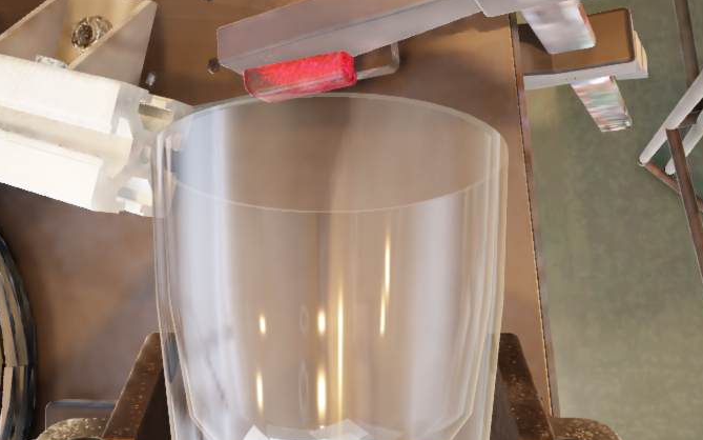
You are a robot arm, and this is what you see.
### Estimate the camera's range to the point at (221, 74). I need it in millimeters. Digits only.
264

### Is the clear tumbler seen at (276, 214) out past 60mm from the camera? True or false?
True.

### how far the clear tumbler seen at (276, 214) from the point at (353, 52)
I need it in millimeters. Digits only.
122

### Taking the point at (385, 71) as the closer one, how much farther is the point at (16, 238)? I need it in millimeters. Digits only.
56

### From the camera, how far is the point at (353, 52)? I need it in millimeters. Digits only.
241

